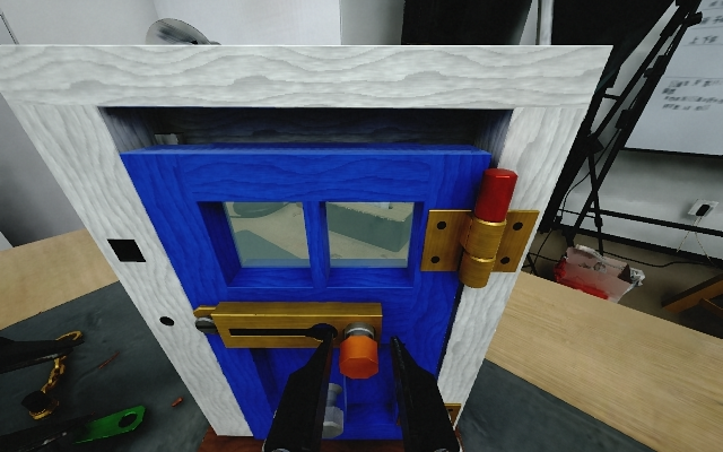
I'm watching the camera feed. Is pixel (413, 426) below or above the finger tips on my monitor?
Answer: below
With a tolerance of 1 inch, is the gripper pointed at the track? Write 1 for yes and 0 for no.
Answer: 0
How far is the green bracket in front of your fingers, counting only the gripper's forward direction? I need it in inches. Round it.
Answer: 3
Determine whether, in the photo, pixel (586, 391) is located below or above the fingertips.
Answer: below
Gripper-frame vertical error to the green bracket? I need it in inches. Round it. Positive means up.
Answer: -7
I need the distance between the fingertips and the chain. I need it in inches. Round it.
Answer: 15
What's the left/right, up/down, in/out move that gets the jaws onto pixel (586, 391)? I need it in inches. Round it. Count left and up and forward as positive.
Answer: [-11, -7, 5]
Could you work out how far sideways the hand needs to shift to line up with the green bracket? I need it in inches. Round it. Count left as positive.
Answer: 11
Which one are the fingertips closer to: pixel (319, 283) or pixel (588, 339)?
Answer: pixel (319, 283)
